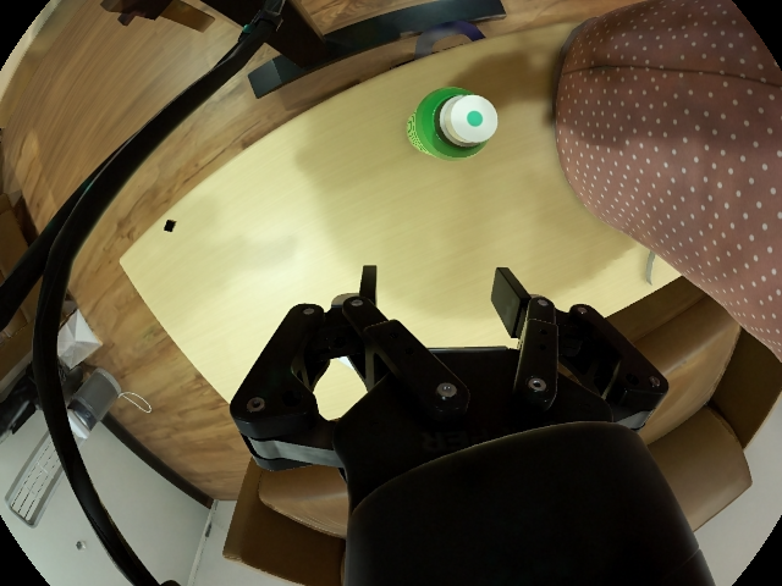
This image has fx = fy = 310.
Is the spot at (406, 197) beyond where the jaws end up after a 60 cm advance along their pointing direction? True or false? False.
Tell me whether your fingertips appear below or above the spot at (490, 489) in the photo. Above.
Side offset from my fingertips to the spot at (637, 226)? Right by 26.4 cm.
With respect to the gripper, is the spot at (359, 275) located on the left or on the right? Left.
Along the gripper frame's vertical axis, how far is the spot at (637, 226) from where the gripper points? Up by 1.1 cm.
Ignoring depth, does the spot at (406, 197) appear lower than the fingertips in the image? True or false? False.
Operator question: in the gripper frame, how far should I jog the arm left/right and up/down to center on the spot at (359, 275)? Left by 6.4 cm, down by 11.4 cm.
